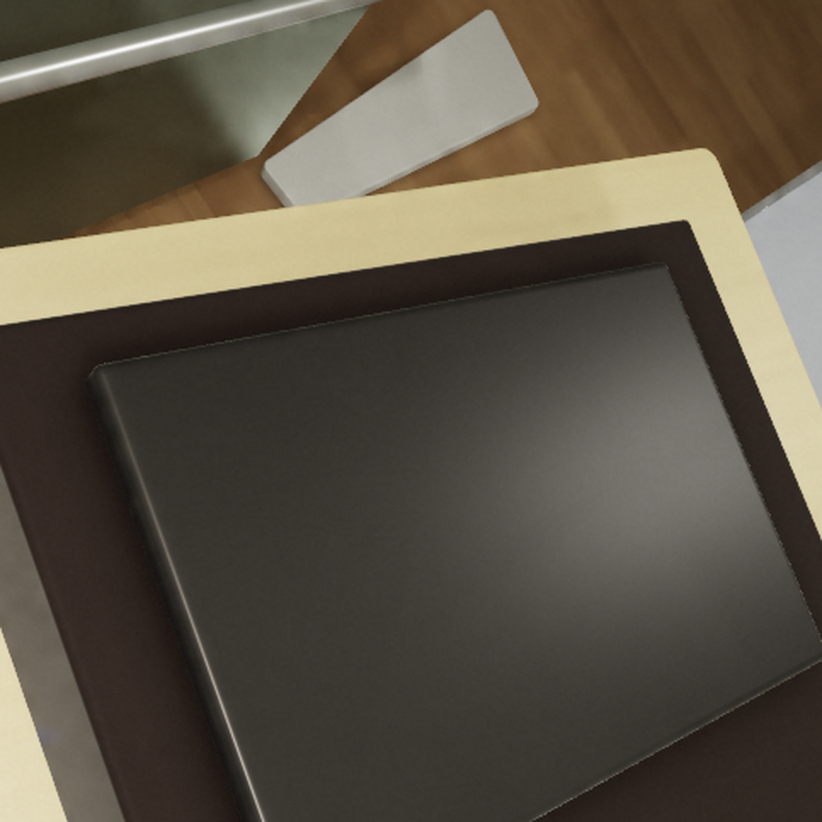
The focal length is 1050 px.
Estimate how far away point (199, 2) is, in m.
1.07
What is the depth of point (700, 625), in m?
0.53
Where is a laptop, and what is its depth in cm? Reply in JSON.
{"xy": [564, 601], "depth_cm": 48.9}
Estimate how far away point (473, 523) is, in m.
0.48
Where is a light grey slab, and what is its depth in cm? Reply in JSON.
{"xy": [298, 186], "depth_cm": 173.4}
